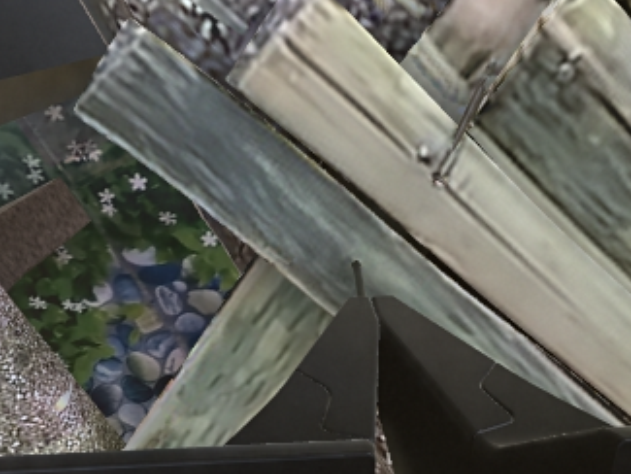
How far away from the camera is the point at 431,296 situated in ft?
0.462

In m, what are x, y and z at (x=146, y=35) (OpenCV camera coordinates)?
(-0.033, -0.040, 0.123)

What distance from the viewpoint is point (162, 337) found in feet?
2.774

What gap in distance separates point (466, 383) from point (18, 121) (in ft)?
2.537

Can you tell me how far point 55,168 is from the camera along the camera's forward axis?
2.468 ft

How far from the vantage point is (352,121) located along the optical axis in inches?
4.94

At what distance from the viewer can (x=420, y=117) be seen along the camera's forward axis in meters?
0.126

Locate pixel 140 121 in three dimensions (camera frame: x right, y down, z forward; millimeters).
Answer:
(-36, -24, 128)

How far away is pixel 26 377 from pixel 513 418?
447mm

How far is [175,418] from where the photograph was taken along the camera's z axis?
0.169 m

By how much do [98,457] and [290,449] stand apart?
0.037 ft

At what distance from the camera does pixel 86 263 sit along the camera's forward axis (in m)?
0.797

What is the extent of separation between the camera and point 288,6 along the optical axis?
0.389 ft

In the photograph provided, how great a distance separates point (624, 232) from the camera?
0.434 ft

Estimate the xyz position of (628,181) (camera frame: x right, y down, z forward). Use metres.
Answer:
(0.069, -0.012, 0.127)
